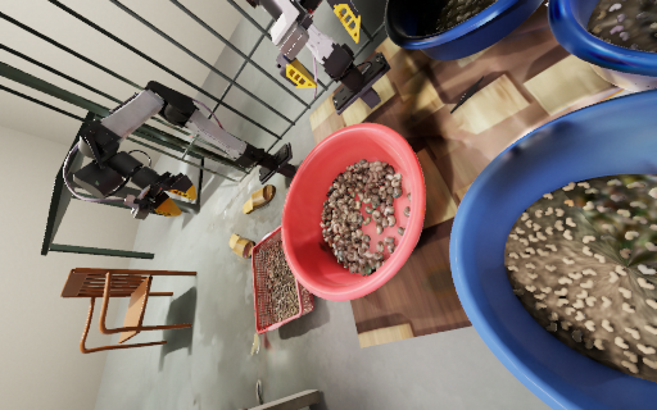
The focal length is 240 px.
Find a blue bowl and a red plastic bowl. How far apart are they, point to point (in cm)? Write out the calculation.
Blue bowl: at (585, 140), depth: about 34.6 cm
Red plastic bowl: at (377, 141), depth: about 61.7 cm
Difference in the image plane: about 25.7 cm
Depth difference = 61.7 - 34.6 = 27.1 cm
Straight-line distance = sqrt(difference in the image plane^2 + depth difference^2) = sqrt(25.7^2 + 27.1^2) = 37.3 cm
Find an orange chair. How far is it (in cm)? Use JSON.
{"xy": [80, 277], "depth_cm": 121.7}
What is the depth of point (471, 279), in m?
0.374
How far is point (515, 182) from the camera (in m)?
0.402
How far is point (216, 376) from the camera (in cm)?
107.5
